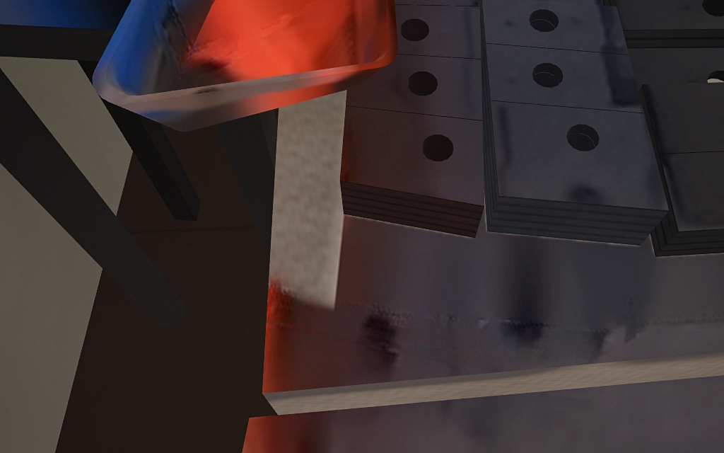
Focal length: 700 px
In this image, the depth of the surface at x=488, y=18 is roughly 0.447 m.
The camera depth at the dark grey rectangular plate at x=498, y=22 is 0.446 m.
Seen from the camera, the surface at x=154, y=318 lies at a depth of 1.152 m.
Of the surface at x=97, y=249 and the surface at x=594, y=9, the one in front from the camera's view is the surface at x=594, y=9.
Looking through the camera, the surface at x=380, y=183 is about 0.402 m away.
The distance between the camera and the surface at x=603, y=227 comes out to 0.413 m.
